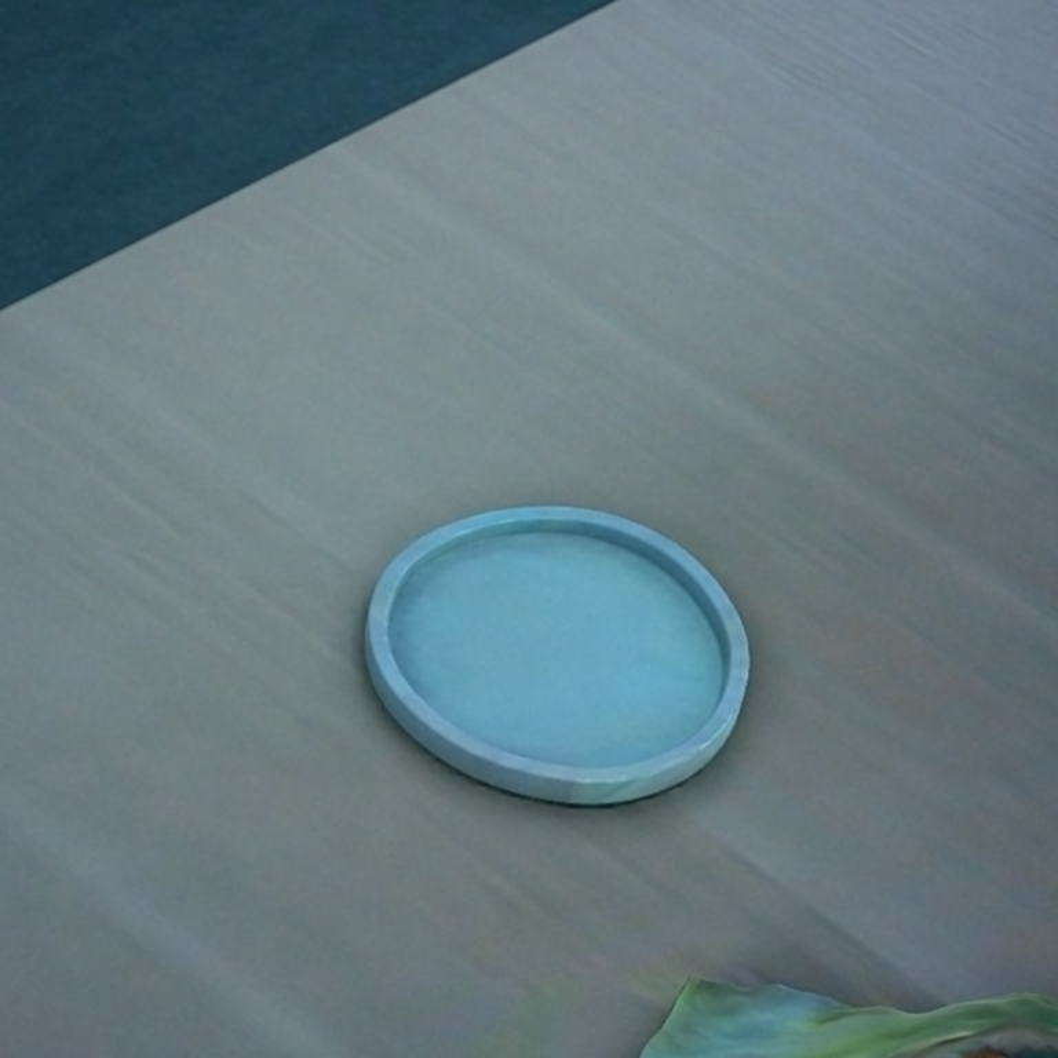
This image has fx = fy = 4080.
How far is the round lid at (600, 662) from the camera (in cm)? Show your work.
True size ~ 6.9 cm
Edges: (369, 605), (742, 698)
Size in pixels = sqrt((742 - 369)**2 + (698 - 605)**2) = 384 px
Distance = focal length * true size / size in pixels = 4080 * 6.9 / 384 = 73.3 cm
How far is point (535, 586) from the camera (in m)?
0.748
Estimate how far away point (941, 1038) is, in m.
0.640
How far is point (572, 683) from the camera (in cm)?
73.0
